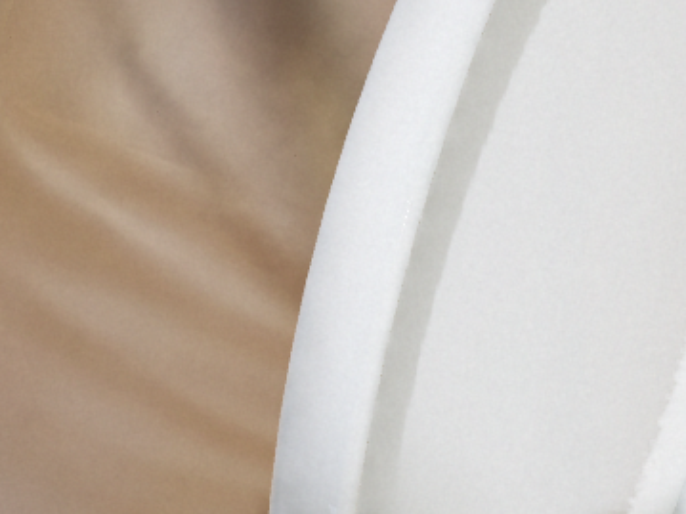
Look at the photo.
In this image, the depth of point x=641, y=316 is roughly 20.4 cm.
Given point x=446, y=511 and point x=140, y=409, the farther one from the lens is point x=140, y=409.
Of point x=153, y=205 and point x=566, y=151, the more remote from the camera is point x=153, y=205.
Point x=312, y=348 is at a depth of 9.2 cm.
